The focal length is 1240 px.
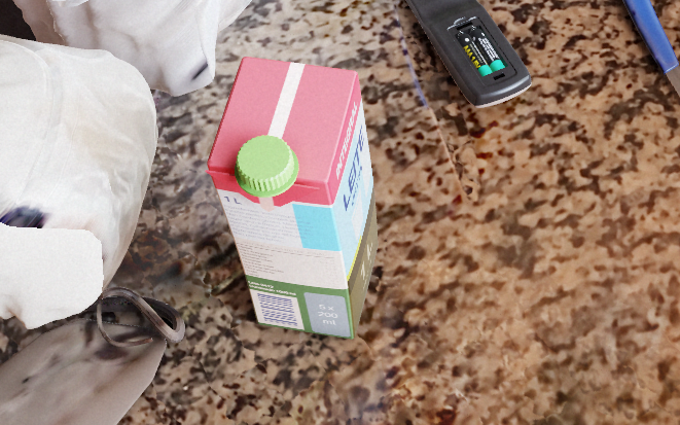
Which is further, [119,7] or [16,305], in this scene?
[119,7]

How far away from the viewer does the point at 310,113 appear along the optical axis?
2.319 feet

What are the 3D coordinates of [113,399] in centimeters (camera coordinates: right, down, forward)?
(-15.5, 12.8, 84.8)

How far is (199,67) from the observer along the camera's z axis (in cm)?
91.9

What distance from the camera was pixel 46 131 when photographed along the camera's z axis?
0.784m

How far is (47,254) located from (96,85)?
0.396ft

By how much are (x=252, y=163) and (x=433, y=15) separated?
34.6 centimetres

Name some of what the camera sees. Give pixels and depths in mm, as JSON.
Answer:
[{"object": "dark curled strap", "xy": [127, 302], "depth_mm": 878}, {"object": "milk carton", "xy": [322, 268], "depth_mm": 777}]

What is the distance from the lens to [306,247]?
0.756m

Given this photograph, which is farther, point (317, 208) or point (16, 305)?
point (16, 305)

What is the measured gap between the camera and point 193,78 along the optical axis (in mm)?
923

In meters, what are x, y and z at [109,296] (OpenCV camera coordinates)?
(-0.164, 0.060, 0.882)

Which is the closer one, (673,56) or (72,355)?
(72,355)

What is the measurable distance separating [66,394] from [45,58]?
0.229m

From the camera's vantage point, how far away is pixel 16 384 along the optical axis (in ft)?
2.819

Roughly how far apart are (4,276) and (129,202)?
9.5 centimetres

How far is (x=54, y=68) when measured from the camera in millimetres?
812

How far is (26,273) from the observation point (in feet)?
2.632
